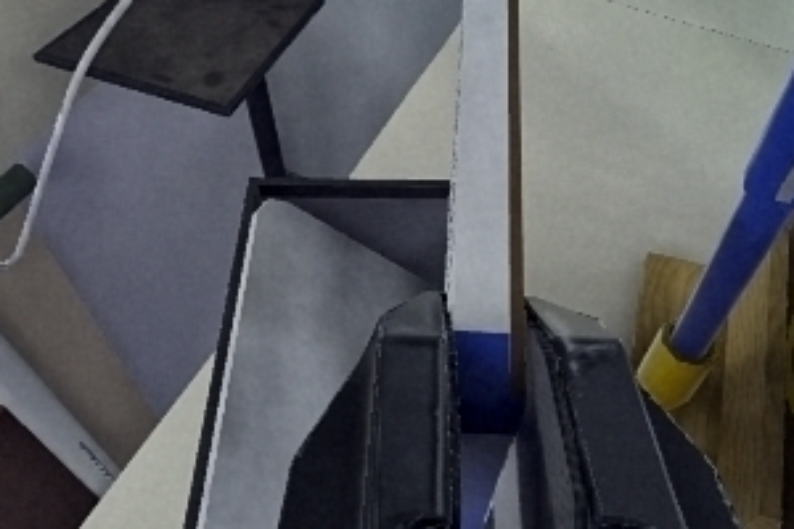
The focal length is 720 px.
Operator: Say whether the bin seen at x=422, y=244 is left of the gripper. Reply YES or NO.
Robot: YES
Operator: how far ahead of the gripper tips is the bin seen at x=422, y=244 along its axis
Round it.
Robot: About 11 cm along the axis.
